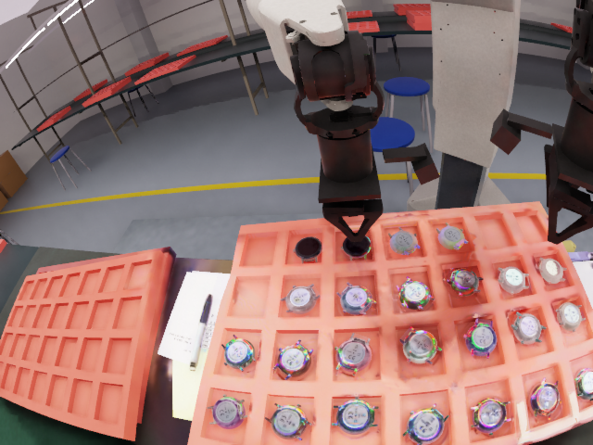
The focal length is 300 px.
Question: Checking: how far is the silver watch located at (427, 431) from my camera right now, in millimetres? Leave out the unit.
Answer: 235

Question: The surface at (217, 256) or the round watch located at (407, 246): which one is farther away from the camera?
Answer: surface at (217, 256)

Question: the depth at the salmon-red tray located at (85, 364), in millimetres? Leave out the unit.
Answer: 405

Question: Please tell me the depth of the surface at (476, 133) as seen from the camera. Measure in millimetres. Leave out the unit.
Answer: 592

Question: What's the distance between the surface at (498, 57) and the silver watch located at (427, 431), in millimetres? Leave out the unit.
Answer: 649

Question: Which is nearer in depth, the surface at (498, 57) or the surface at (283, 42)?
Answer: surface at (283, 42)

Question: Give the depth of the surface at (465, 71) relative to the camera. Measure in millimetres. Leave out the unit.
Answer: 514

